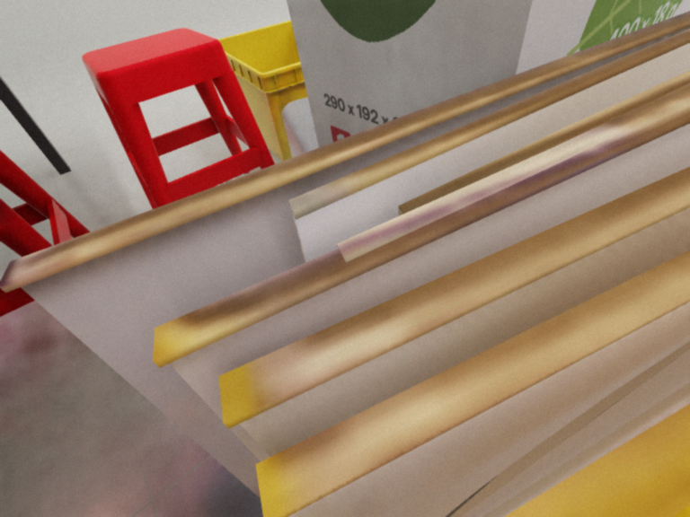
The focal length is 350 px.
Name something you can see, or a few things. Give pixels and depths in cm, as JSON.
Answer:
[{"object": "flattened carton", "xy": [483, 425], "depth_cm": 8.2}, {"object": "red stool", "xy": [204, 64], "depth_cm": 73.5}]

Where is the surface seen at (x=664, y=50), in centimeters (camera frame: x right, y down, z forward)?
(12.0, -7.8, 13.1)

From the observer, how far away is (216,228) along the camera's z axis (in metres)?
0.108

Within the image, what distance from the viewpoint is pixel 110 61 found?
711 millimetres

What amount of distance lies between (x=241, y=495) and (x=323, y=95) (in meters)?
0.576

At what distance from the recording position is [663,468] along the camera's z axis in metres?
0.041

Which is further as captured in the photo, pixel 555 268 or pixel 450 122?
pixel 450 122

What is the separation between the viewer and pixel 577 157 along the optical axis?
0.090 meters

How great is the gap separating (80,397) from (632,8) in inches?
37.36

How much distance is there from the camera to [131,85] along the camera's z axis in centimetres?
68.1

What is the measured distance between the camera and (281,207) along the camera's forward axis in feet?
0.378

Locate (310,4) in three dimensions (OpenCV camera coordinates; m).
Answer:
(-0.026, -0.194, 0.265)

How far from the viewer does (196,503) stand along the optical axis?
536 mm

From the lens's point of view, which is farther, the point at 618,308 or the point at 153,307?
the point at 153,307

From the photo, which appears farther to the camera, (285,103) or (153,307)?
(285,103)

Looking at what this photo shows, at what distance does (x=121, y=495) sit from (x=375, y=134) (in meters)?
0.709

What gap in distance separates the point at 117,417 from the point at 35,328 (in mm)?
380

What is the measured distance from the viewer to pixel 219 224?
108mm
